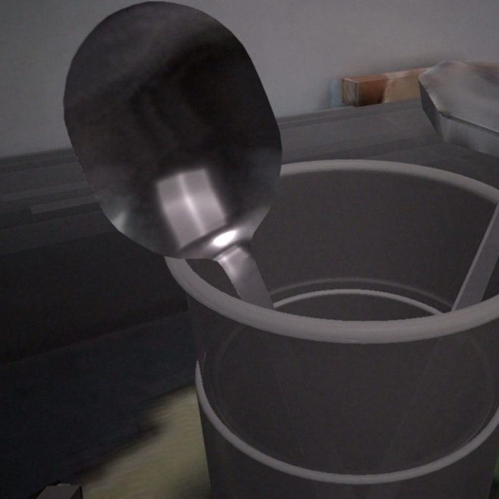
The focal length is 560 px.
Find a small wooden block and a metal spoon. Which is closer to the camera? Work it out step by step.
Small wooden block: at (409, 87), depth ≈ 68.5 cm
Metal spoon: at (173, 67), depth ≈ 8.9 cm
Depths: 8.9 < 68.5
Answer: metal spoon
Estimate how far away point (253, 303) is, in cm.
10.5
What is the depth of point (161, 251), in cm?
9.5
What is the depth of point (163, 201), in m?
0.097
